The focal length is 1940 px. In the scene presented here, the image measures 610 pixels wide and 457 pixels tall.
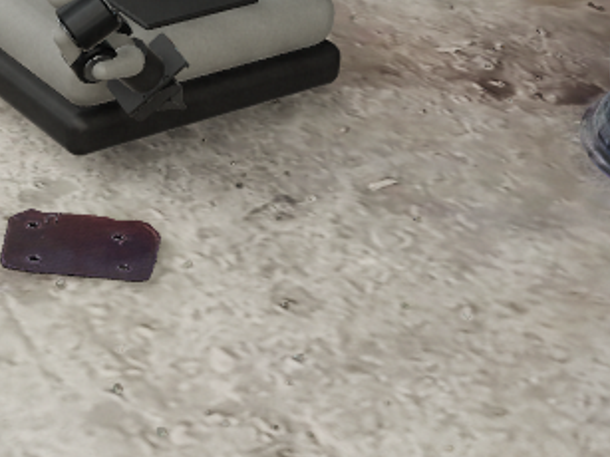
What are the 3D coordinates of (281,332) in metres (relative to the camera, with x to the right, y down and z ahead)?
(-0.031, 0.134, 2.487)

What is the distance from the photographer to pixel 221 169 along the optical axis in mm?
2826

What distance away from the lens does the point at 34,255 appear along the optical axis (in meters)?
2.573

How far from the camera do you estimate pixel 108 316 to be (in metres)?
2.484

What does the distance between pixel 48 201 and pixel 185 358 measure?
16.02 inches

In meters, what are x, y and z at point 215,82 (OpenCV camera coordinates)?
(-0.129, -0.211, 2.815)

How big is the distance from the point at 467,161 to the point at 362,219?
0.251 m

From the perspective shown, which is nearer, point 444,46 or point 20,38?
point 20,38

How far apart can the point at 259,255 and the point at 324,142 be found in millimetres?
343

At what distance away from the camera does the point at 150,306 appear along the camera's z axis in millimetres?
2511

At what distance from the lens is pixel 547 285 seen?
2640 mm

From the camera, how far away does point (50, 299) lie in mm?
2506

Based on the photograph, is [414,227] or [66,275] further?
[414,227]

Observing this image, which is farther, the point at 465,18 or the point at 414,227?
the point at 465,18

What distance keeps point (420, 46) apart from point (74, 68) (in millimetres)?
952

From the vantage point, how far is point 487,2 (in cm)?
340.2

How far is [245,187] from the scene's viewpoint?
2789mm
